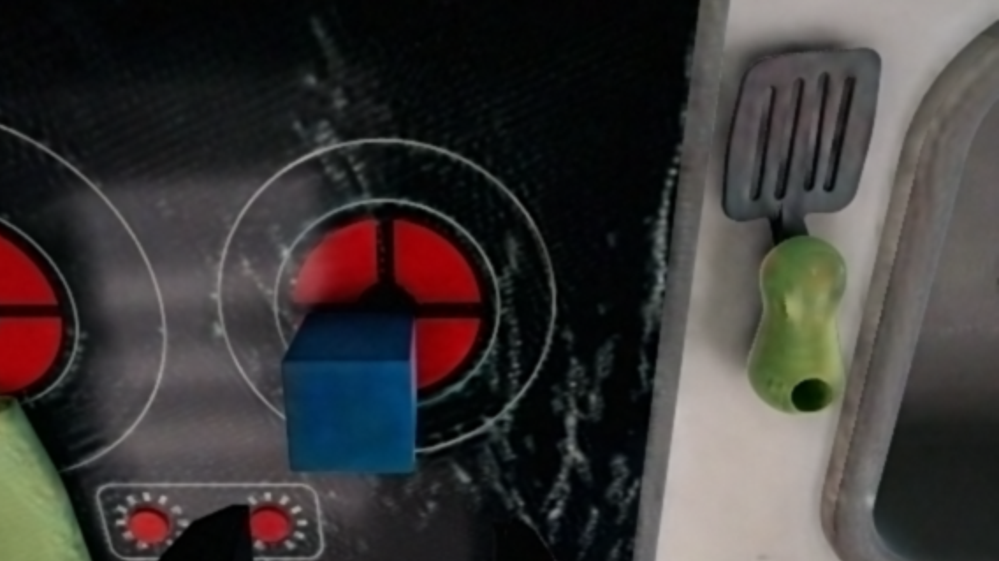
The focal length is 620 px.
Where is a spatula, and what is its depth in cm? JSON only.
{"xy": [799, 359], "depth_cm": 15.5}
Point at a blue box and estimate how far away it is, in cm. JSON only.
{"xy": [345, 359], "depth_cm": 14.1}
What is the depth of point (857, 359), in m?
0.176
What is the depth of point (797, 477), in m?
0.191
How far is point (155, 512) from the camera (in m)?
0.189
